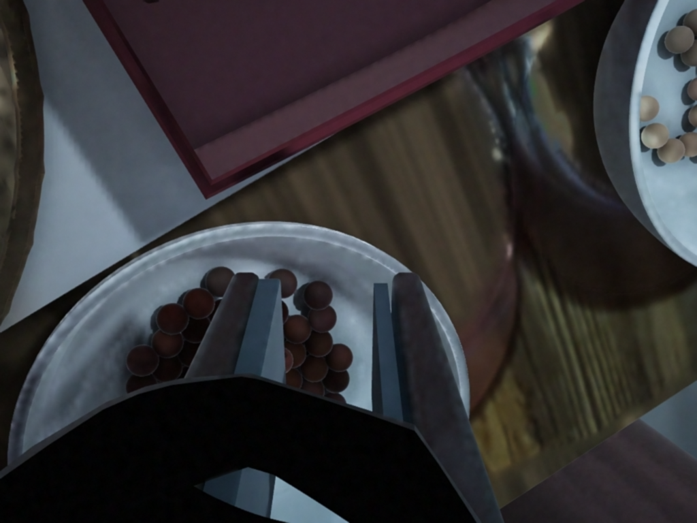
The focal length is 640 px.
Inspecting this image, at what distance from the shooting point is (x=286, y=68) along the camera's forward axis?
0.168m

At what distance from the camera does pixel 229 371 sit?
0.071m

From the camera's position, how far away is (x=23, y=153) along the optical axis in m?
0.141

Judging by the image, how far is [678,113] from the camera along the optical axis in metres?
0.214

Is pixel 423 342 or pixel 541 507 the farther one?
pixel 541 507

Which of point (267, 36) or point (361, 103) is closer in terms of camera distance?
point (361, 103)

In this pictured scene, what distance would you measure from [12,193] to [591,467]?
1.382 ft

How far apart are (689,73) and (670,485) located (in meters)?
0.308

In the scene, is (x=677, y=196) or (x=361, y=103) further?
(x=677, y=196)

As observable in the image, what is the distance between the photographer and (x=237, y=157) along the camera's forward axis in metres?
0.130

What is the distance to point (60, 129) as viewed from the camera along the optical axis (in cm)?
15.8

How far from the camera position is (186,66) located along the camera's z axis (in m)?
0.161

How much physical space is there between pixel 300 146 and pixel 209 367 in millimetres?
61

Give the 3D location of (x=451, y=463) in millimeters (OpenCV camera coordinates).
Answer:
(9, 18, 58)

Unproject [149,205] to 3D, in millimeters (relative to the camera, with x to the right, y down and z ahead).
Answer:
(-53, -15, 170)

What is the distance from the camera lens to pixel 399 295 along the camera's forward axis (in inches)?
3.41

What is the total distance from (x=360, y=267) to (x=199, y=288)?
4.4 cm
